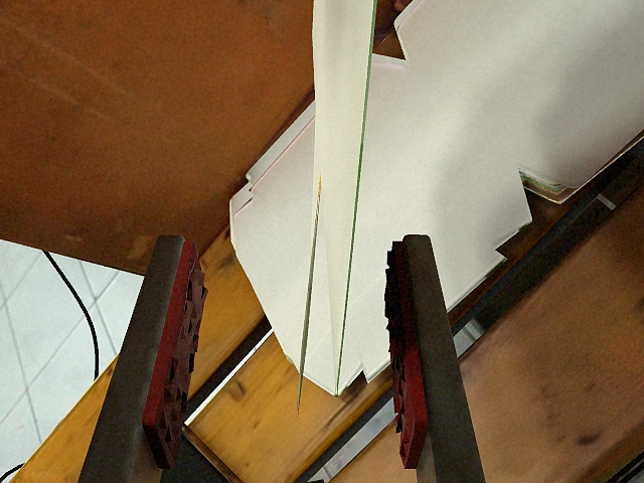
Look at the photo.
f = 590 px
how far apart the box at <349, 65> and the flattened white carton at <255, 175>
Use cm. Answer in a sentence.
A string stretched from the box at <349, 65> to the flattened white carton at <255, 175> would measure 39 centimeters.
What is the distance between the spot at <419, 202> and the spot at <324, 260>, measured point to point? Use cm. Answer in a sentence.
In the real scene, the spot at <419, 202> and the spot at <324, 260> are separated by 7 centimeters, point to point.
From where the camera is, is the box at <349, 65> the more distant one compared to the flattened white carton at <255, 175>?
no
